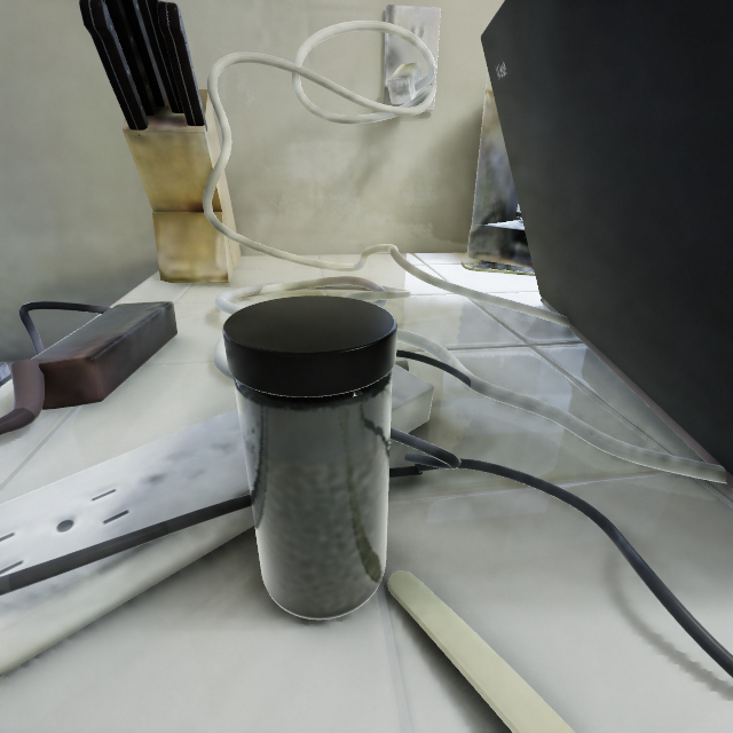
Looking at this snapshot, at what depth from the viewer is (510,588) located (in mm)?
140

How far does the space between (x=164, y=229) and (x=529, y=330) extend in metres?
0.410

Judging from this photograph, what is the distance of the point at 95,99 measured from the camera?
552 mm

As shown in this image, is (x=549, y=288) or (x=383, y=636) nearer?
(x=383, y=636)

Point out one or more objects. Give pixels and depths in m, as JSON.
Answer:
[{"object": "plastic utensil", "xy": [517, 706], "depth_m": 0.100}, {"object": "small dark jar", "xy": [310, 347], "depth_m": 0.092}, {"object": "kitchen knife", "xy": [138, 119], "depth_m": 0.396}, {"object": "power adapter", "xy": [67, 380], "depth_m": 0.235}]

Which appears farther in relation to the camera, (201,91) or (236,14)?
(236,14)

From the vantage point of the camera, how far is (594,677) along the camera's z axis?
0.379 ft

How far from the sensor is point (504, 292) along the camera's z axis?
1.558 ft

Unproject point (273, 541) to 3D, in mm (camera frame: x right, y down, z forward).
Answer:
(-26, 49, 118)

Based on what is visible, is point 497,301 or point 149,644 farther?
point 497,301

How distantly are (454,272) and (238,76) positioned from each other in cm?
38.5

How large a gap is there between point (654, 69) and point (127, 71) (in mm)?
407

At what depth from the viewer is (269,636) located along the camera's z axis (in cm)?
12.5

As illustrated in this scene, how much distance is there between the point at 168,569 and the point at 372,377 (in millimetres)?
102

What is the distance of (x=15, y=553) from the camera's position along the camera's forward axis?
123 millimetres

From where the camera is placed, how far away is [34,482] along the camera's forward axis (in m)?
0.184

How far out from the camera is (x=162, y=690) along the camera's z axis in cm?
11.2

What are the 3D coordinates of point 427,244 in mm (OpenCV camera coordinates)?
(100, -198, 682)
